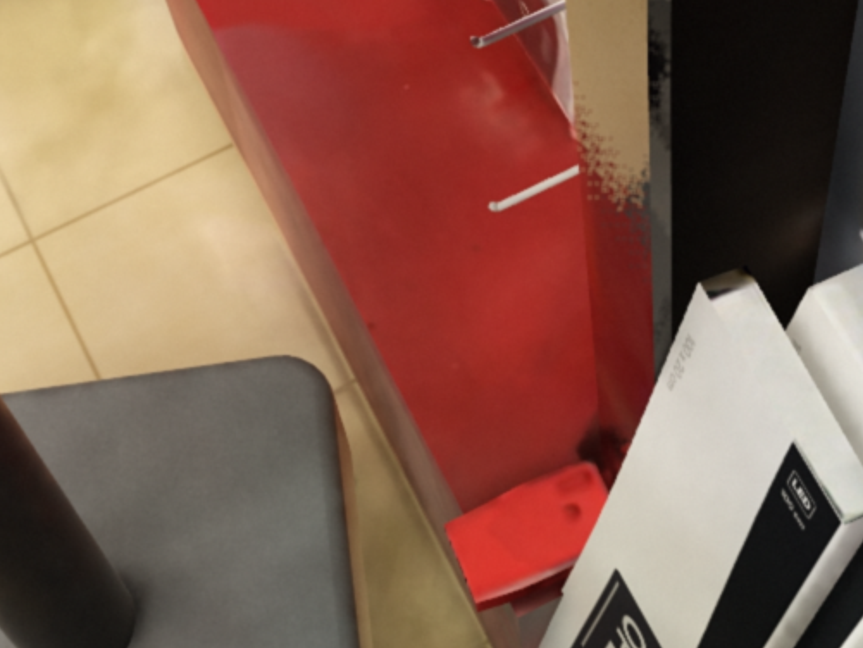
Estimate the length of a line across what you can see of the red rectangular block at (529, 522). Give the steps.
Real size ≈ 9.9 cm
Edges: (514, 488), (556, 581)
Size in pixels = √((556 - 514)² + (581 - 488)²) = 102 px
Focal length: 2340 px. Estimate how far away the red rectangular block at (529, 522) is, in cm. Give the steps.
Distance from the camera = focal length · real size / size in pixels = 2340 · 9.9 / 102 = 227.1 cm
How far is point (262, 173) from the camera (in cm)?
277.5
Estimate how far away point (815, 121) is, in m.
1.811
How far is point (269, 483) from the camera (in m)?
2.548
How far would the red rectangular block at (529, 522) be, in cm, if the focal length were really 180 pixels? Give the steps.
Distance from the camera = focal length · real size / size in pixels = 180 · 9.9 / 102 = 17.5 cm
